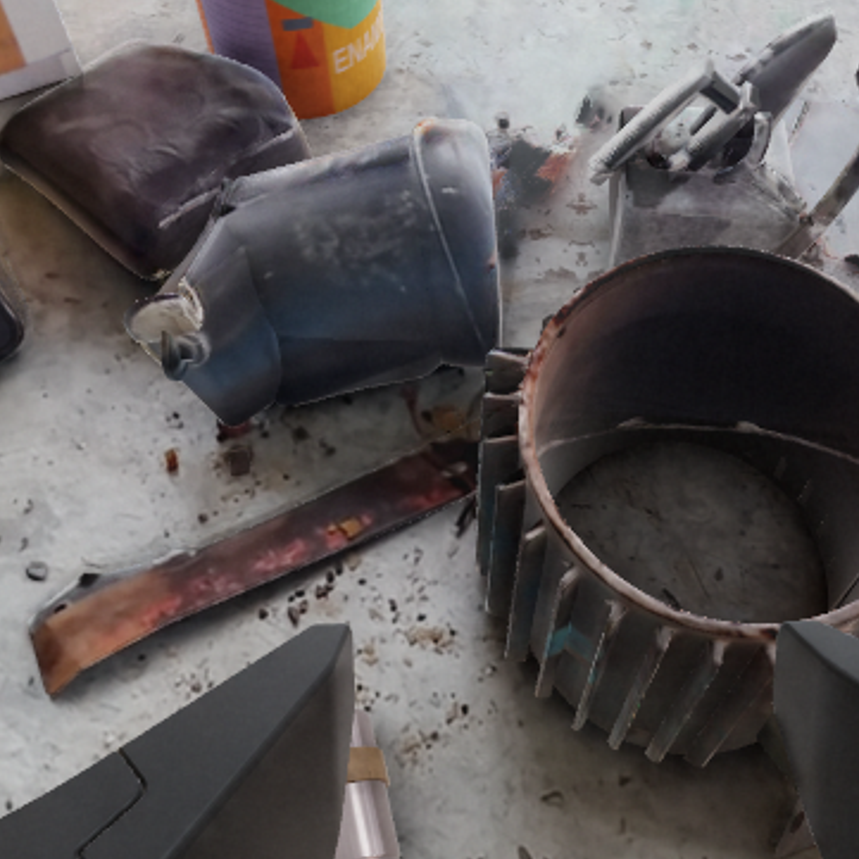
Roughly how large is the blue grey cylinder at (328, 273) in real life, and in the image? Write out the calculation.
Physical span ≈ 12.8 cm
Opposite edges: (123, 323), (494, 233)
Span in the image = √((494 − 123)² + (323 − 233)²) = 382 px
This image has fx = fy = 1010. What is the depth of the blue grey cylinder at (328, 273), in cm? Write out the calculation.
Depth = focal length × physical span ÷ span in the image = 1010 × 12.8 ÷ 382 = 33.8 cm
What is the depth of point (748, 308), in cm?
32.5
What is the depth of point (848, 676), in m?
0.089
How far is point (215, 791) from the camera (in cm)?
6.6
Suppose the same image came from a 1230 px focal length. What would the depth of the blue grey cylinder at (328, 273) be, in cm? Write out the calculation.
Depth = focal length × physical span ÷ span in the image = 1230 × 12.8 ÷ 382 = 41.2 cm
